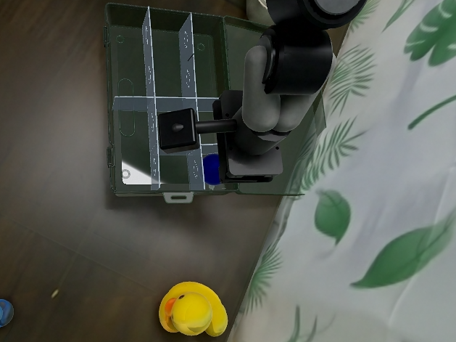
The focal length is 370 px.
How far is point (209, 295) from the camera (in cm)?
53.3
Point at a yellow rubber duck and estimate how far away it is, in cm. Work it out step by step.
Position in the image: (185, 308)
Edges: (159, 306), (225, 310)
Apparent span = sqrt((225 - 159)^2 + (310 - 306)^2) = 66 px
True span ≈ 9.4 cm
Depth = focal length * true span / apparent span = 370 * 9.4 / 66 = 52.7 cm
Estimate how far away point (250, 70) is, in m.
0.330
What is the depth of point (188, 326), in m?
0.479
